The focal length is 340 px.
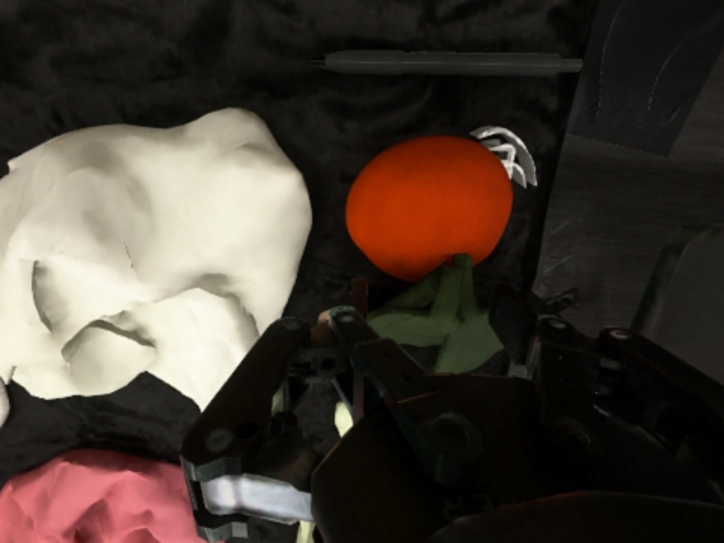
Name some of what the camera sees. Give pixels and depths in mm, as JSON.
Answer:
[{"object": "white cloth", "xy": [198, 234], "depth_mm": 165}, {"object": "pen", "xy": [466, 68], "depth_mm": 176}]

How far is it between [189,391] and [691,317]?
0.413 metres

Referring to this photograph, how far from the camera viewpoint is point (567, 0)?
173mm

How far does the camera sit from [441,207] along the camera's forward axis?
0.145 meters

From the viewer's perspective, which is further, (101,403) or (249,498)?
(101,403)

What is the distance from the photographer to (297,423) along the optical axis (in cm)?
8.4

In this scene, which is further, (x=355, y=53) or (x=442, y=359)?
(x=442, y=359)

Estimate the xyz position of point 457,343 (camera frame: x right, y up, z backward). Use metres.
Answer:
(0.056, -0.042, -0.199)

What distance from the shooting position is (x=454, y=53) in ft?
0.573

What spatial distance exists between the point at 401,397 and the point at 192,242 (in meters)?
0.132

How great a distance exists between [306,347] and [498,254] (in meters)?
0.155

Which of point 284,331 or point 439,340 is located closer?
point 284,331

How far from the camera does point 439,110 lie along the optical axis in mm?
191

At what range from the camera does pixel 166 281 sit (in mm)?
162

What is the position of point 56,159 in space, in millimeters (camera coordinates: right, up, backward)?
(-140, 51, -155)

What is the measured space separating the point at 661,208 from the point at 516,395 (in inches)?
54.96

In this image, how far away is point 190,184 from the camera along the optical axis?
16.5 cm

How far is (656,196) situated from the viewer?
42.94 inches
